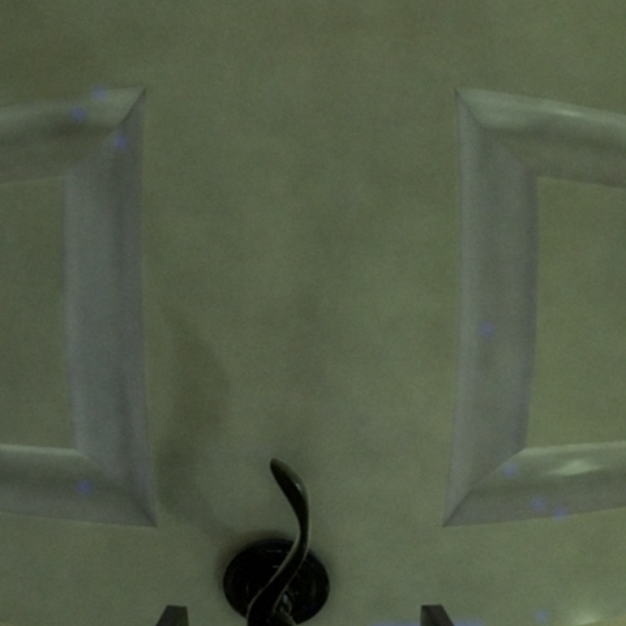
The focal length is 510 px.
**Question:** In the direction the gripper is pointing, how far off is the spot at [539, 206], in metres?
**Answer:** about 0.064 metres

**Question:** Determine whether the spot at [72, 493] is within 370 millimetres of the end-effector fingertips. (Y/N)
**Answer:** Y

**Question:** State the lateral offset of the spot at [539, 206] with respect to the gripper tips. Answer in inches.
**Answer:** 5.3 inches to the right

